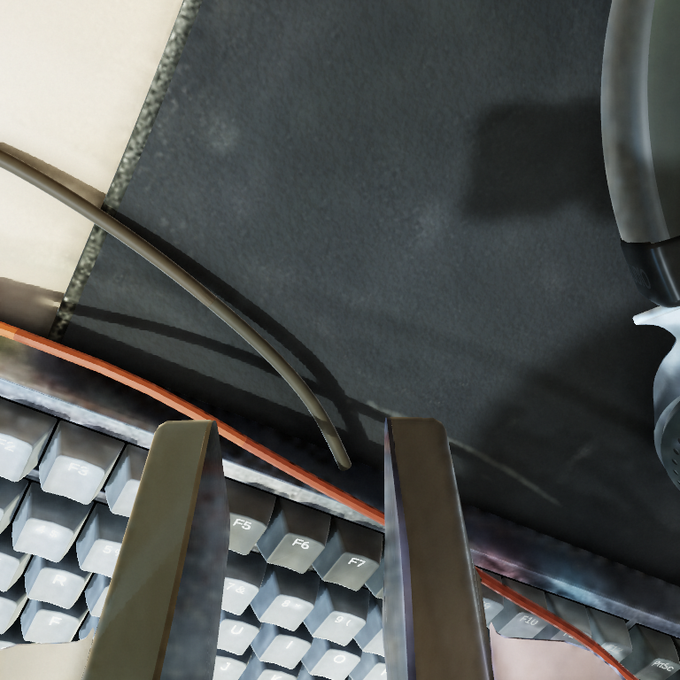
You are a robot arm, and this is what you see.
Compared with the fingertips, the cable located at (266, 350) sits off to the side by 1.7 cm left.
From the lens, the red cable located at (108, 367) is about 19.0 cm away.
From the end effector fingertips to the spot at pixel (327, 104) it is 12.8 cm.
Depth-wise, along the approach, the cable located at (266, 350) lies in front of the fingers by 10.3 cm.
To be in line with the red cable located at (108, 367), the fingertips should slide 5.8 cm left.
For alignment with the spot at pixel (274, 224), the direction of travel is left.
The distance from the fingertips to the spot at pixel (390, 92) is 13.2 cm.
